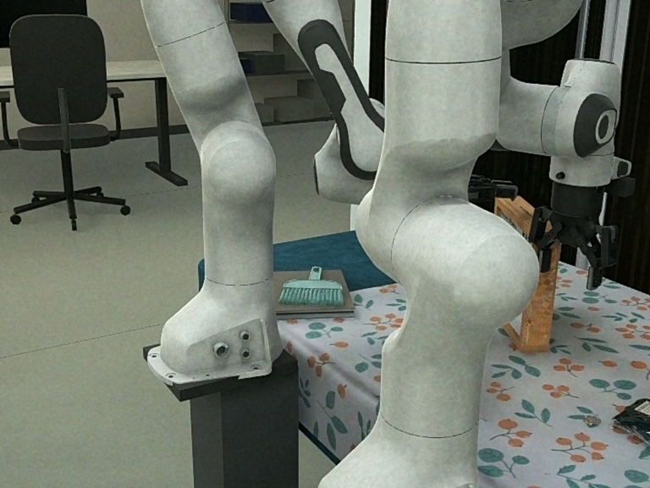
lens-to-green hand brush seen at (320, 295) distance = 155 cm.
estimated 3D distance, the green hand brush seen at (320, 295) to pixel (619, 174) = 60 cm.
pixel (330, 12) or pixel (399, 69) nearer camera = Pixel (399, 69).
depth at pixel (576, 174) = 117 cm.
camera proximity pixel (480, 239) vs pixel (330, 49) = Pixel (480, 239).
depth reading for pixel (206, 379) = 124 cm.
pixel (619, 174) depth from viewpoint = 121 cm.
